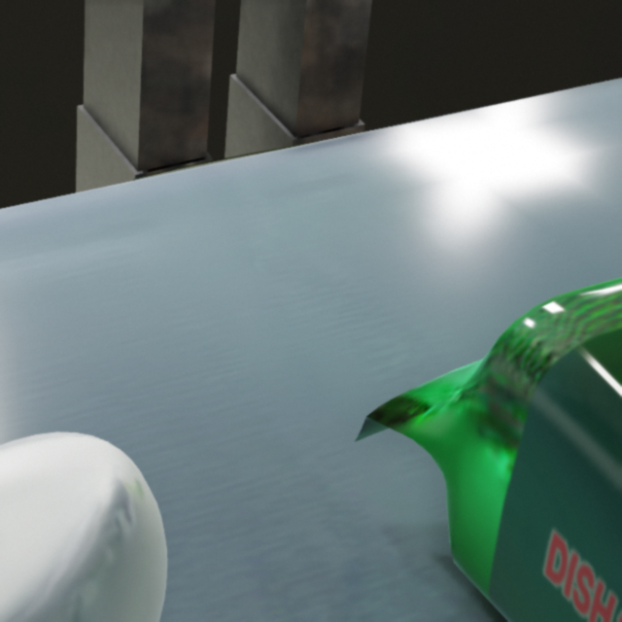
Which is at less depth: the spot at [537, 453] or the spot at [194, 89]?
the spot at [537, 453]
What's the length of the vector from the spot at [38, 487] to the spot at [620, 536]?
about 8.4cm
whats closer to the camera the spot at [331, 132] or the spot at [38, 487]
the spot at [38, 487]
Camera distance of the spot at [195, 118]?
about 108.7cm
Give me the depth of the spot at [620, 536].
about 30.0cm
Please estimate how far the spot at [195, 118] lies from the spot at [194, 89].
about 1.7cm
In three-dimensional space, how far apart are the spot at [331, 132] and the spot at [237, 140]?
about 7.5cm
